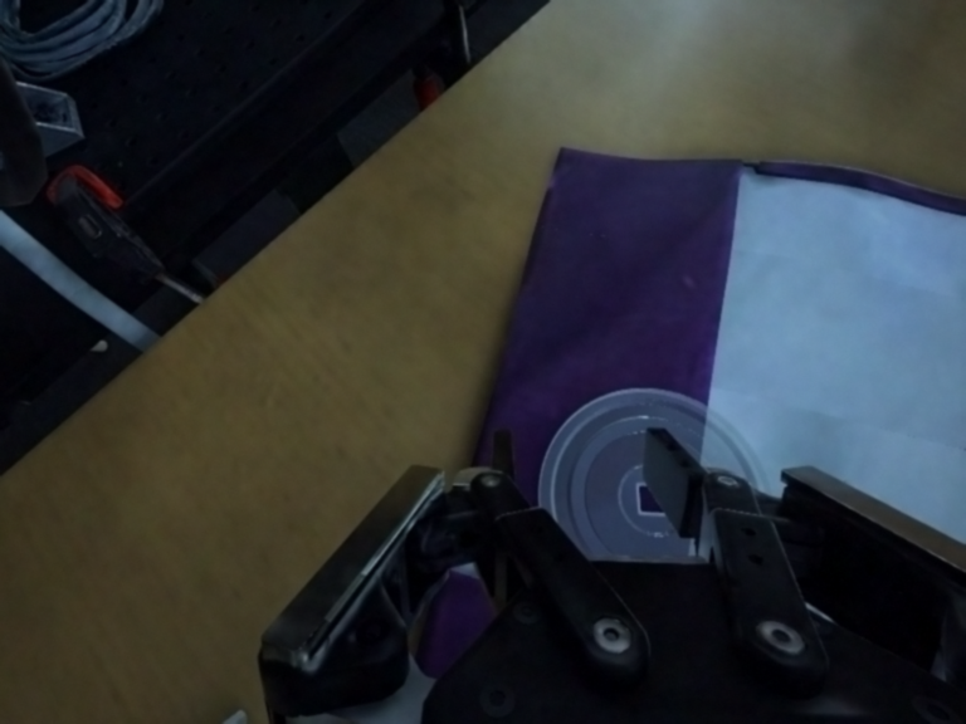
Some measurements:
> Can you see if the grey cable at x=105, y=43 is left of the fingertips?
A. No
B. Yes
B
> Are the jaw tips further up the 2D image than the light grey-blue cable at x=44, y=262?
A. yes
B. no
B
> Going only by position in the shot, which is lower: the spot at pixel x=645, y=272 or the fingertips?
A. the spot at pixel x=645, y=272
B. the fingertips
B
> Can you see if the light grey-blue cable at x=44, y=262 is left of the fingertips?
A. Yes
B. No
A
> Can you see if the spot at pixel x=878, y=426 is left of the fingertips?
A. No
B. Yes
A
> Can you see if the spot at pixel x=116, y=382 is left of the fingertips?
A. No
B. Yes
B
